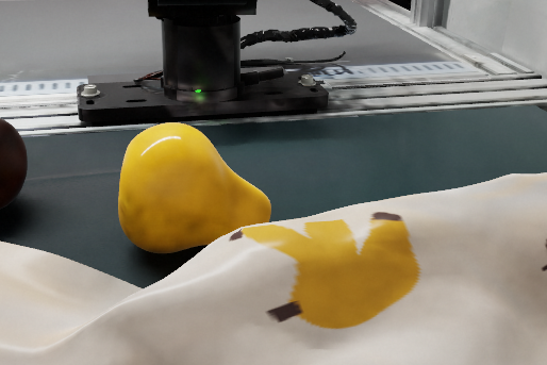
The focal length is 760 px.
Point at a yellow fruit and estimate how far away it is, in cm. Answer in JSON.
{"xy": [168, 201], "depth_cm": 36.6}
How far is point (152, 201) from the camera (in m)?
0.366
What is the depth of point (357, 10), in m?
0.986
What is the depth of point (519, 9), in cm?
76.5
